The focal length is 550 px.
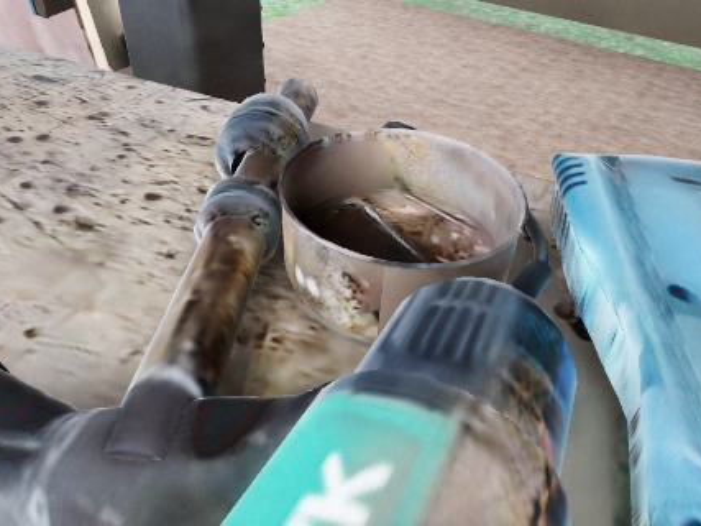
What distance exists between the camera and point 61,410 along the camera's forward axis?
6.54 inches

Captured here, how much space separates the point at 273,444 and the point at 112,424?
0.155ft

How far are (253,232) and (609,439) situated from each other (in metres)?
0.161

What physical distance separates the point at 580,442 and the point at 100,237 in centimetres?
23.4

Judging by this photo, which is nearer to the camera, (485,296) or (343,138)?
(485,296)

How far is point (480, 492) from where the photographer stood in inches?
4.32

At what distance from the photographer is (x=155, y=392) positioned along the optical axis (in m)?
0.168

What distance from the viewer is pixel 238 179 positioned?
258 mm

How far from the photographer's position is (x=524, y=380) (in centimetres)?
14.2

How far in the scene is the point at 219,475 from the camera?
6.04 inches

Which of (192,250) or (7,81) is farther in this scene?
(7,81)

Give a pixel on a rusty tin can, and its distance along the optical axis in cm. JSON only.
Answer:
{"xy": [398, 207], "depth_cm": 29.2}

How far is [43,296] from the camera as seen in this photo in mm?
242

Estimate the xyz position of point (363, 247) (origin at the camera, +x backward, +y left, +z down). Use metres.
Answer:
(-0.265, -0.006, -0.007)

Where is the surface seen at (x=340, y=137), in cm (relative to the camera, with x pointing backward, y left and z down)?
(-27.8, 0.5, -6.3)

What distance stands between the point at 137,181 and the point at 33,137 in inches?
3.64

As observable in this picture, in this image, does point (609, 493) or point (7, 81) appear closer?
point (609, 493)

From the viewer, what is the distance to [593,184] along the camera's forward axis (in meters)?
0.233
